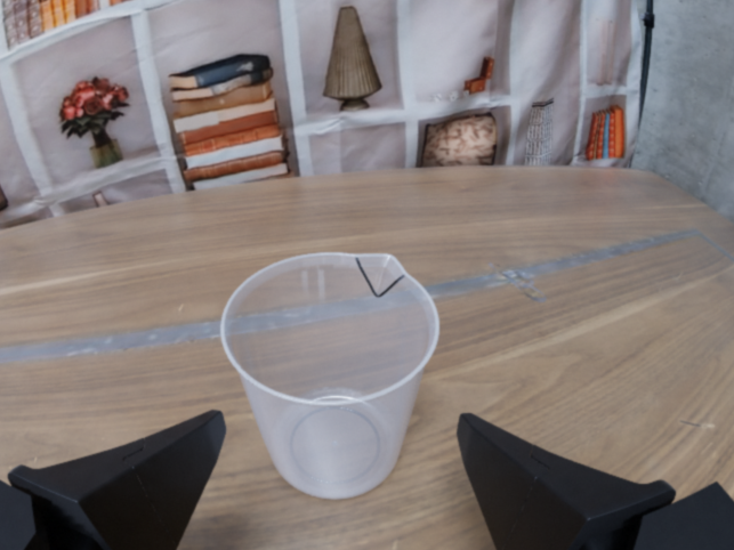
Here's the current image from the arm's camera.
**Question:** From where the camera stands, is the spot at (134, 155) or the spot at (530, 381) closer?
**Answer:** the spot at (530, 381)

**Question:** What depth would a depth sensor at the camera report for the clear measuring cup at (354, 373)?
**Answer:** 19.6 centimetres

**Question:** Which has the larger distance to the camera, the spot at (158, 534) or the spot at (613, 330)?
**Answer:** the spot at (613, 330)

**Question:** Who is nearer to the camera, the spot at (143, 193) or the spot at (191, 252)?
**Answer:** the spot at (191, 252)

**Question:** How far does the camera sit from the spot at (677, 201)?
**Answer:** 53.3 centimetres

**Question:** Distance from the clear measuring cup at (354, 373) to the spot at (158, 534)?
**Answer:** 13.3 centimetres

